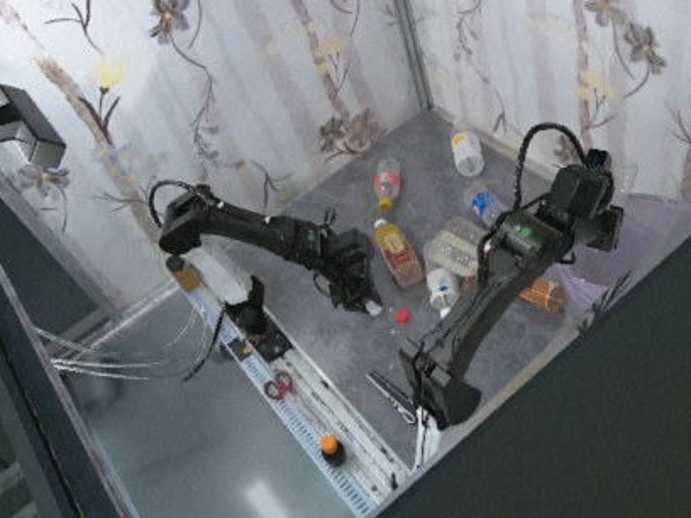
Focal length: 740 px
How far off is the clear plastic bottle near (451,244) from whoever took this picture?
5.2 ft
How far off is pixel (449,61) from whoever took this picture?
6.2 ft
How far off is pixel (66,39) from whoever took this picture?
4.7 ft
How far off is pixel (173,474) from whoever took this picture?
5.1 ft
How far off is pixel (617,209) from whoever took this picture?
3.7 ft
